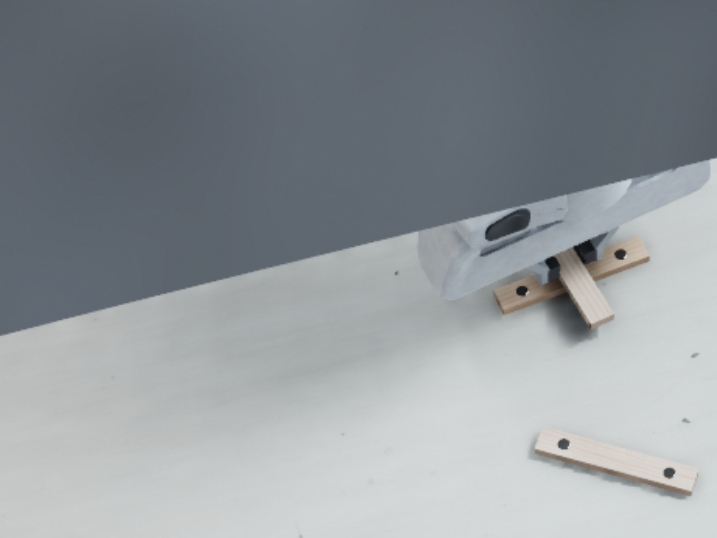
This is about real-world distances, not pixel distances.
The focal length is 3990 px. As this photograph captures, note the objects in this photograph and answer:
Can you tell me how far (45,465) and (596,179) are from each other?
93.6 cm

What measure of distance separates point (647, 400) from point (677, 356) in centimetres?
3.8

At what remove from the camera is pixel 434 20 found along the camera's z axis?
1.61m

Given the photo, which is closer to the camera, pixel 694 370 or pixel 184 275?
pixel 184 275

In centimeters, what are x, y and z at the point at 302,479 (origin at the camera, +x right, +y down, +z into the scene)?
(-3.6, 13.7, 259.4)

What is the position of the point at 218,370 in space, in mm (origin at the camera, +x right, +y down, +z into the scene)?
(-93, 67, 2641)

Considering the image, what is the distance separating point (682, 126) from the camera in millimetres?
1725

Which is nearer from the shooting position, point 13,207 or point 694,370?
point 13,207

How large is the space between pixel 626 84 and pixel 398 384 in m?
0.96

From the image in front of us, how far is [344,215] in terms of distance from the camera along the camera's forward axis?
1.72 metres

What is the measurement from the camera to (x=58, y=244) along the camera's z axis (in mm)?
1680

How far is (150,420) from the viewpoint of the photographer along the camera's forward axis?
262.4 cm

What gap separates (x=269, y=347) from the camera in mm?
2649

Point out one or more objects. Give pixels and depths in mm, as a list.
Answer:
- plain wooden stick (574,271): 2643 mm

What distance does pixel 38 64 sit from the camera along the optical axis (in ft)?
5.15

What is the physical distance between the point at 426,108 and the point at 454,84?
0.057 ft

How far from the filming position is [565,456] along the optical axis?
2584 mm

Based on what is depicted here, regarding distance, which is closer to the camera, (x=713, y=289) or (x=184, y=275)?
(x=184, y=275)
